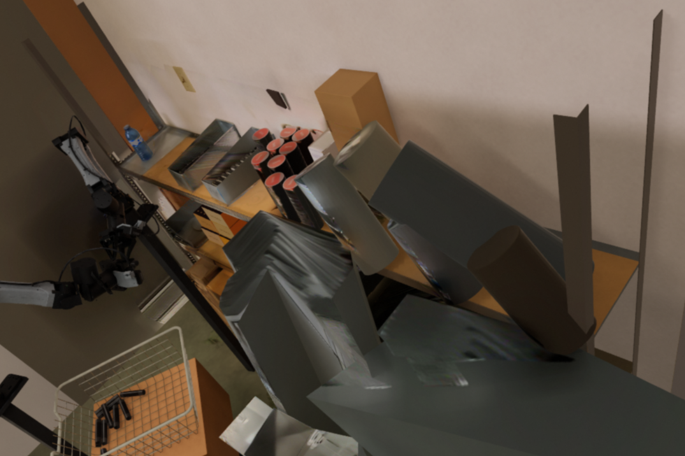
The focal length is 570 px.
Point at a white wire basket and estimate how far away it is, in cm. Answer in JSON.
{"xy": [183, 351], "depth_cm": 190.6}
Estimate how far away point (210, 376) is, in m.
2.174
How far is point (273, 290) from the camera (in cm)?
168.2
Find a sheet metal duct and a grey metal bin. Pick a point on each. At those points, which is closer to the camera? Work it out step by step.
Sheet metal duct: pixel (269, 442), depth ≈ 174.7 cm
Grey metal bin: pixel (228, 194), depth ≈ 207.5 cm
Compare the depths: 174.7 < 207.5
Closer to the camera: sheet metal duct
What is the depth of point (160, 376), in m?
2.093
